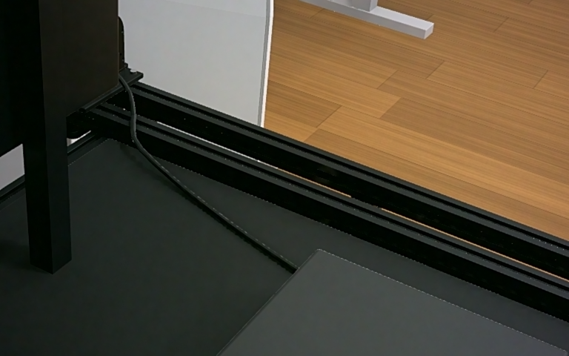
Question: Which is nearer in depth, pixel [102, 156] or pixel [61, 101]?
Answer: pixel [61, 101]

Question: Checking: how far is pixel [80, 318] from my camera right now? A rough figure will do.
Answer: ~99 cm

Question: Taking 200 cm as the threshold, is pixel [58, 203] beyond it from the camera?
Answer: no

Question: In this picture, how far from the camera is pixel [378, 303]? A rough figure will do.
Answer: ~94 cm

Question: Please tell me the depth of pixel [75, 144] as seen from the camera. A rough figure will do.
Answer: ~126 cm

Question: What depth does the camera see pixel [78, 222] at? A rough figure will do.
Answer: ~112 cm

